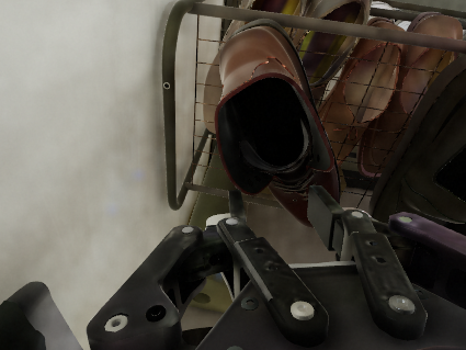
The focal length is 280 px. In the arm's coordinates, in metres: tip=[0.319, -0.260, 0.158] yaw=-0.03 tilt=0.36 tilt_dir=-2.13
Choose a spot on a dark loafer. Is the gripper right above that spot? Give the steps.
Dark loafer: pixel (463, 132)
Where the gripper would land: (276, 86)
Gap right in the picture ≈ 0.190 m
Gap up in the picture ≈ -0.027 m
Picture right, in the arm's axes = (cos(yaw), sin(yaw)) = (cos(-0.03), sin(-0.03)) = (1.000, -0.030)
Picture up, in the arm's axes = (-sin(yaw), cos(yaw)) = (0.030, 1.000)
Move = gap right × picture right + gap up × picture up = 0.190 × (1.000, -0.030) + (-0.027) × (0.030, 1.000) = (0.189, -0.033) m
Goal = tip + move = (0.319, -0.260) + (0.189, -0.033) = (0.508, -0.293) m
Distance to move = √(0.189² + (-0.033)²) = 0.192 m
Lined up (within 0.02 m)? 0.192 ≥ 0.02, so no
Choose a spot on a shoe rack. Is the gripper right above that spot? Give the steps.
Shoe rack: pixel (456, 45)
Where the gripper would land: (276, 86)
Gap right in the picture ≈ 0.192 m
Gap up in the picture ≈ 0.036 m
Picture right, in the arm's axes = (cos(yaw), sin(yaw)) = (cos(-0.03), sin(-0.03)) = (1.000, -0.030)
Picture up, in the arm's axes = (-sin(yaw), cos(yaw)) = (0.030, 1.000)
Move = gap right × picture right + gap up × picture up = 0.192 × (1.000, -0.030) + 0.036 × (0.030, 1.000) = (0.193, 0.030) m
Goal = tip + move = (0.319, -0.260) + (0.193, 0.030) = (0.512, -0.230) m
Distance to move = √(0.193² + 0.030²) = 0.195 m
Lined up (within 0.02 m)? 0.195 ≥ 0.02, so no
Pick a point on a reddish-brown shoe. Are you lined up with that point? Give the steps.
Reddish-brown shoe: pixel (274, 156)
Where the gripper would land: (276, 86)
Gap right in the picture ≈ 0.005 m
Gap up in the picture ≈ -0.094 m
Picture right, in the arm's axes = (cos(yaw), sin(yaw)) = (cos(-0.03), sin(-0.03)) = (1.000, -0.030)
Picture up, in the arm's axes = (-sin(yaw), cos(yaw)) = (0.030, 1.000)
Move = gap right × picture right + gap up × picture up = 0.005 × (1.000, -0.030) + (-0.094) × (0.030, 1.000) = (0.002, -0.094) m
Goal = tip + move = (0.319, -0.260) + (0.002, -0.094) = (0.321, -0.354) m
Distance to move = √(0.002² + (-0.094)²) = 0.094 m
Lined up (within 0.02 m)? 0.094 ≥ 0.02, so no
